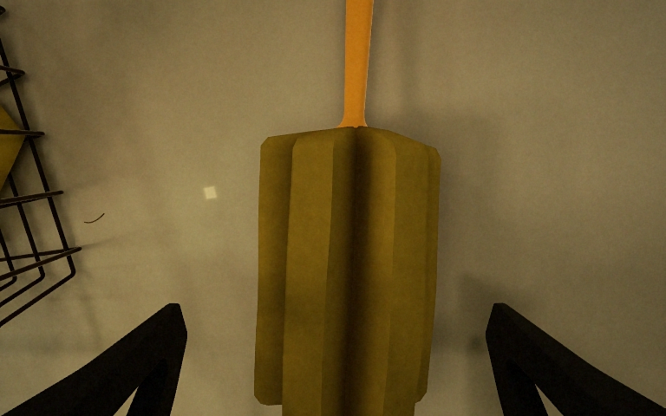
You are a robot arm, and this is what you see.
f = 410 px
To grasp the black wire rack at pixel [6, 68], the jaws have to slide left.
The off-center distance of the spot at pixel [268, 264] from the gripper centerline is 2.0 cm to the left.
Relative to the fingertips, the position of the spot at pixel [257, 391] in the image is lower.
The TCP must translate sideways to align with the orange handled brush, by 0.4 cm to the right.
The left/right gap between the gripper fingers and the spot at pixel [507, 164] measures 5.6 cm to the right.
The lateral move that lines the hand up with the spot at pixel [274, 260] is 1.8 cm to the left.
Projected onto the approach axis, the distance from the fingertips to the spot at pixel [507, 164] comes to 3.6 cm.
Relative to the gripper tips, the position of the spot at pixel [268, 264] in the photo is higher.
